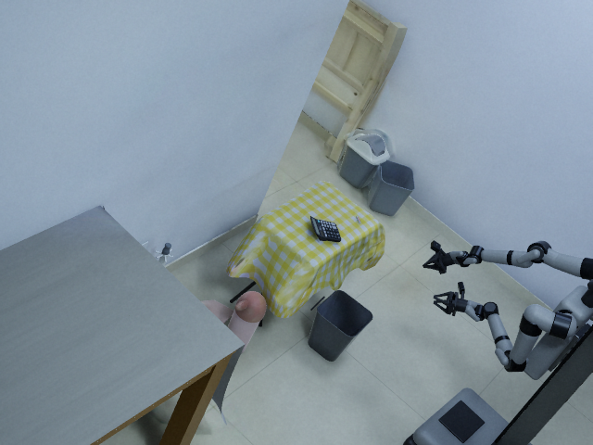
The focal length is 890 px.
> Which of the dark grey bin at 330,317 and the trash bin at 358,147 is at the front, depth-wise?
dark grey bin
> the depth at the point at 107,224 in meters?
3.39
> How far away from the viewer does the black calculator at 330,235 sit in meters?
4.03
